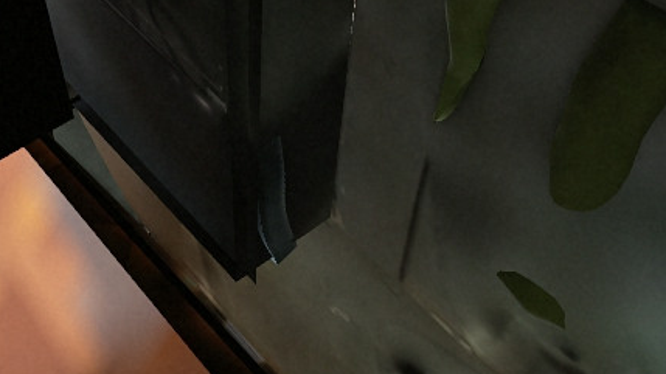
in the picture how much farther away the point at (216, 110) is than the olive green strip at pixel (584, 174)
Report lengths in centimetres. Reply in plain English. Along the optical axis, the point at (216, 110) is offset behind the olive green strip at pixel (584, 174) by 21 cm.
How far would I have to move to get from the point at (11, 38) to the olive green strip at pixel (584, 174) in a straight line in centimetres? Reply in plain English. From the point at (11, 38) to the olive green strip at pixel (584, 174) it is 74 cm.
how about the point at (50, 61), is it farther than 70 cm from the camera Yes
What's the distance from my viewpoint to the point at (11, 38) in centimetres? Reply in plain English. The depth of the point at (11, 38) is 130 cm.
